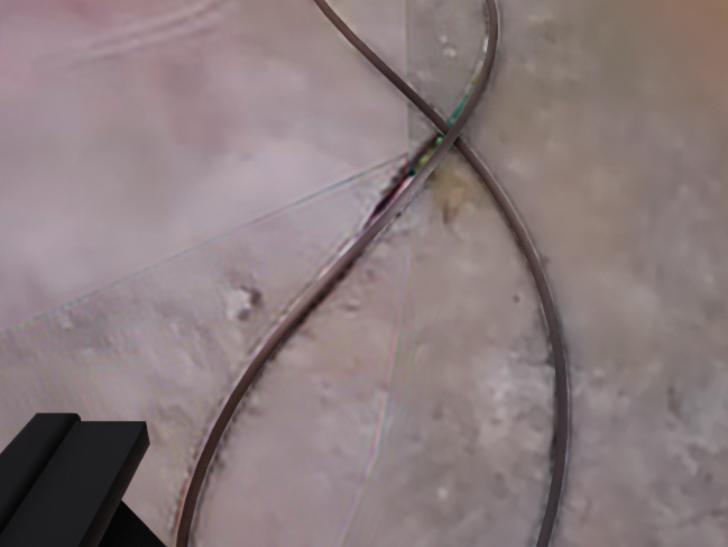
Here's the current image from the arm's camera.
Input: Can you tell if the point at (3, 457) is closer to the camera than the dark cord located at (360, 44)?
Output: yes
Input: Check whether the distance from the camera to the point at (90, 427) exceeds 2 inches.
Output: yes
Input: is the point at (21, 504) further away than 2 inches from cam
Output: yes
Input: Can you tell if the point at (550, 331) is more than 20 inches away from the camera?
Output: yes
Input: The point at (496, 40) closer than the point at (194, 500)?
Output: no
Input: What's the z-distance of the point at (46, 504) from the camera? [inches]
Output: 3.2 inches
